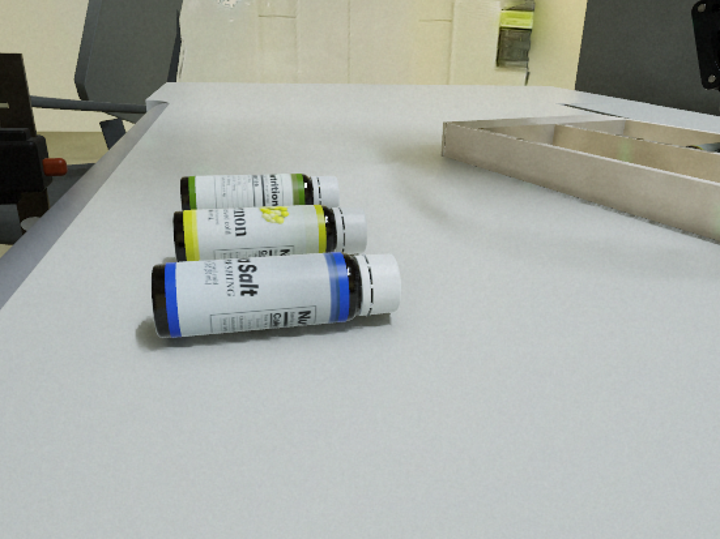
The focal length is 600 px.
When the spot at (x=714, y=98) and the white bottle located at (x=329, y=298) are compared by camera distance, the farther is the spot at (x=714, y=98).
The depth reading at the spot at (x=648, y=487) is 132 mm.
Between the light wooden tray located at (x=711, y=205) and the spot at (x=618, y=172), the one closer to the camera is the light wooden tray located at (x=711, y=205).
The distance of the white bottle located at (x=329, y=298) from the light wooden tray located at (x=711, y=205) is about 217 mm.
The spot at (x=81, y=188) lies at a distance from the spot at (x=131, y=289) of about 191 mm.
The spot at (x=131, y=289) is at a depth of 230 mm.
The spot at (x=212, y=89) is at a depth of 986 mm.
